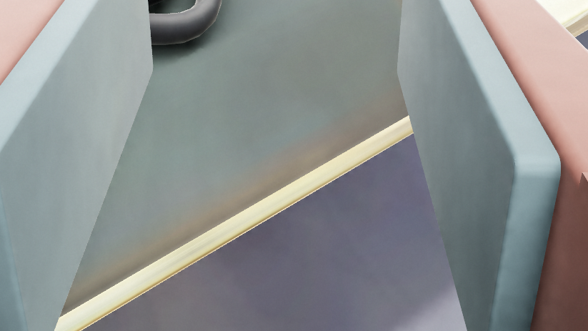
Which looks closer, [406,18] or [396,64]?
[406,18]

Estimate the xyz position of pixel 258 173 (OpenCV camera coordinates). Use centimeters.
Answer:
(-0.6, 0.1, 15.0)

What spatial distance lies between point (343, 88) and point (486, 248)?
10.3cm

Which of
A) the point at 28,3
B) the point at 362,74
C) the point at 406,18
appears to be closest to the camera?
the point at 28,3

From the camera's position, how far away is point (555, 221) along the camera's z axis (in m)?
0.054

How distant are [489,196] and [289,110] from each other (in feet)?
0.322

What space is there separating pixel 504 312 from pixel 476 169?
0.012 m

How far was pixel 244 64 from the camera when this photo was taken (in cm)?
15.6

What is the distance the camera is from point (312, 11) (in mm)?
165

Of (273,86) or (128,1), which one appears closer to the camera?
(128,1)

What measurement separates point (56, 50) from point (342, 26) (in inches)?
4.09

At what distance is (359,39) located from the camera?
0.546ft

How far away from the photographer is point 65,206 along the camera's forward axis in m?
0.070

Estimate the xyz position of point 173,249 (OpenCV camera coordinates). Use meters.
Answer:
(-0.021, 0.014, 0.140)

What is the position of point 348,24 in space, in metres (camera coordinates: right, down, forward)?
(0.011, -0.029, 0.167)

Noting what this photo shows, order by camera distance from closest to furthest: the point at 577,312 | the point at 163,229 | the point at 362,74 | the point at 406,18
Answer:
the point at 577,312
the point at 406,18
the point at 163,229
the point at 362,74

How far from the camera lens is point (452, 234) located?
2.90 inches

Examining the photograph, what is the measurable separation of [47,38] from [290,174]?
85 millimetres

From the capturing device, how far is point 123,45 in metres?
0.093

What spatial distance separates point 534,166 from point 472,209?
0.51 inches

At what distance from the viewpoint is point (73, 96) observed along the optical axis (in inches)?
2.83

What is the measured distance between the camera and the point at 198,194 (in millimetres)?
145

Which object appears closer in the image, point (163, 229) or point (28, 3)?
point (28, 3)
